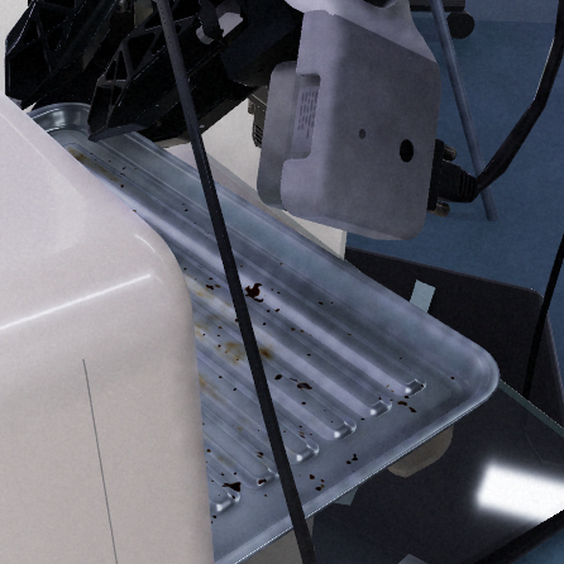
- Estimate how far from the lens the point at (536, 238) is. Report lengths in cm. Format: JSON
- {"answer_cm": 187.1}
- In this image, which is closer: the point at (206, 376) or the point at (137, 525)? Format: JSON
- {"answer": "point at (137, 525)"}
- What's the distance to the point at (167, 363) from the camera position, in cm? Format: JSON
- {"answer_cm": 18.2}
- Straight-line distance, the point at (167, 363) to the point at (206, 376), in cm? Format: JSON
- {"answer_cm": 12.8}
